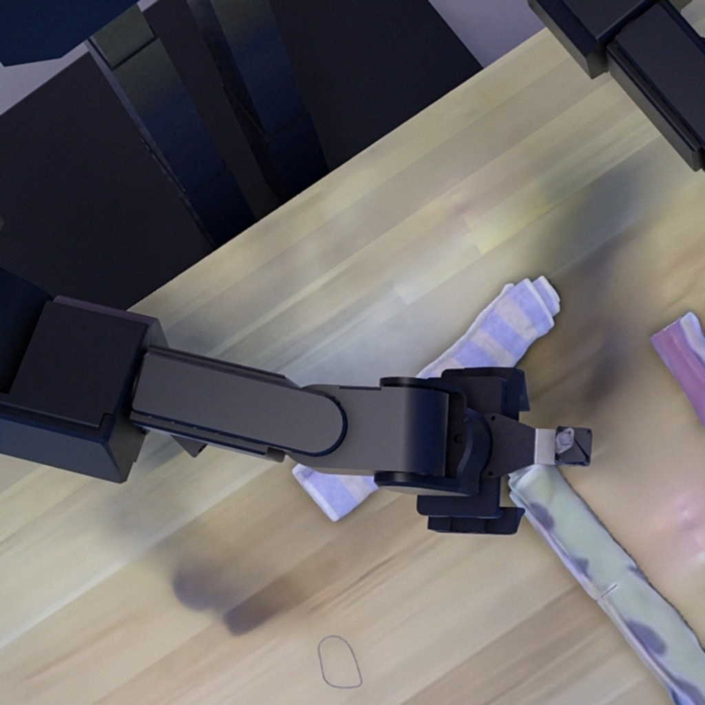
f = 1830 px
> If I'm looking through this camera, how far away is the green patterned rolled towel @ column 532, row 483? Answer in feet. Format: JSON
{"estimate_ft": 4.9}
> Work out how far the spot at pixel column 354, row 540 is from the camera's viewpoint. Answer in feet. Format: JSON
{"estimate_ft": 5.0}
> Looking at this photo, what's the depth of the spot at pixel column 509, row 15? Answer in feet. Format: JSON
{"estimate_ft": 7.8}
> Compute the norm of the vector from the green patterned rolled towel @ column 532, row 483 to the spot at pixel column 493, row 468. Answer in feet. Format: JSON
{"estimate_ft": 0.6}
